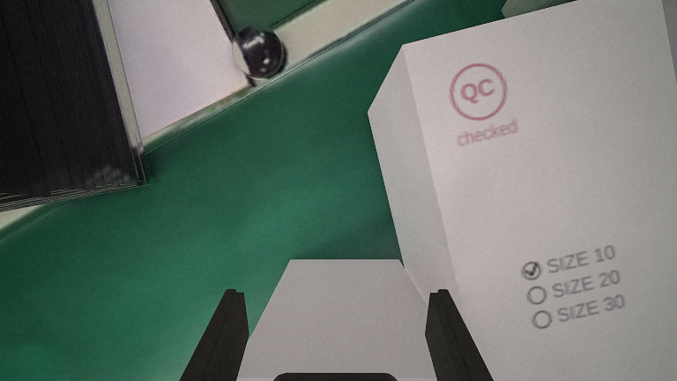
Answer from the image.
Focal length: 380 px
What's the remaining forward stroke to point column 113, row 146? (Unit: inches)
Approx. 7.9 in
how far is the hand from point column 510, row 317 at the finger tips
(Unit: inches)
Approx. 3.2 in
Could you estimate how far point column 672, row 93 is from the fingertips of the gripper? (Unit: inches)
Approx. 6.7 in
